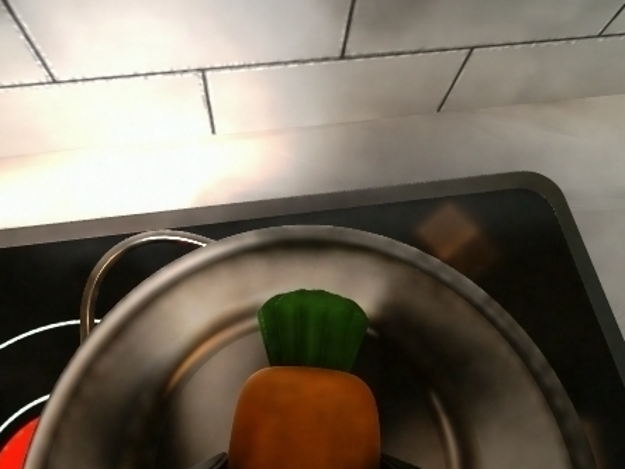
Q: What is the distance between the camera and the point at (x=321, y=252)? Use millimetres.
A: 118 mm, roughly.
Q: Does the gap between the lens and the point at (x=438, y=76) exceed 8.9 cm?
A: Yep
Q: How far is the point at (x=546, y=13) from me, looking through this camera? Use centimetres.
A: About 16.1 cm from the camera.
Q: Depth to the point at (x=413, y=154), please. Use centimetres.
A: The camera is 19.3 cm from the point at (x=413, y=154).
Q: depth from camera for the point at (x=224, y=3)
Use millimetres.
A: Somewhere near 133 mm.
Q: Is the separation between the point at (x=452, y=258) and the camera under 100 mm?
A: Nope
